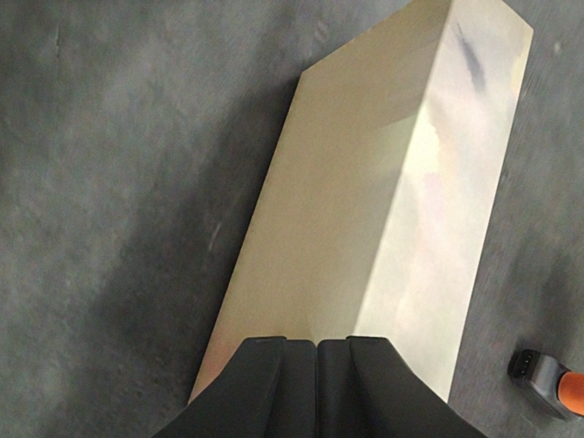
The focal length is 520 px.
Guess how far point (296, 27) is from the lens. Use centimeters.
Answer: It's 36.7 cm away.
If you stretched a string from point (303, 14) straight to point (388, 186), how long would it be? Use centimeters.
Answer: Around 20.9 cm, point to point.
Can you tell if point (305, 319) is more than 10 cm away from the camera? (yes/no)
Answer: yes
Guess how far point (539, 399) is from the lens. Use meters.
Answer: Approximately 0.434 m.
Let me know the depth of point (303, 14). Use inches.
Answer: 14.6 in.
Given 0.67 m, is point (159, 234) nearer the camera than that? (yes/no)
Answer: yes
